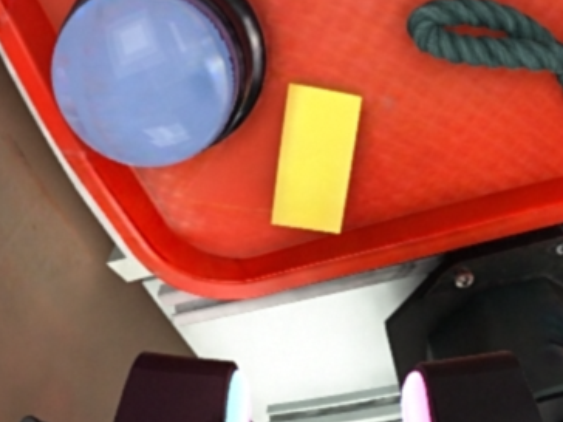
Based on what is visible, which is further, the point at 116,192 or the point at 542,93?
the point at 116,192

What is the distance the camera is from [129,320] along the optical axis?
0.878ft

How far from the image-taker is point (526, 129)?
0.589 feet

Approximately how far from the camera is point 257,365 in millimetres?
336

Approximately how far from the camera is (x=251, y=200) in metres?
0.215

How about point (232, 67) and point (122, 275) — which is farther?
point (122, 275)

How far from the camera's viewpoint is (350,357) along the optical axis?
0.323 metres

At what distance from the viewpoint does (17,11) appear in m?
0.150

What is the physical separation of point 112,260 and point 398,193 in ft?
0.579

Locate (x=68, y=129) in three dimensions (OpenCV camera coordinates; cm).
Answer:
(-9.5, -3.9, 18.0)

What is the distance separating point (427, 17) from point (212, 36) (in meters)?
0.079

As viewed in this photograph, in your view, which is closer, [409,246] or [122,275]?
[409,246]

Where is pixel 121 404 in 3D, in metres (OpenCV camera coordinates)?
(-0.039, 0.044, 0.091)

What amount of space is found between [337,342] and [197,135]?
212mm

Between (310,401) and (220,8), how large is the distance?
328 millimetres

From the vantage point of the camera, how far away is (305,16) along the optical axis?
162mm

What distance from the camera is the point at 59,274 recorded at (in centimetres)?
21.7
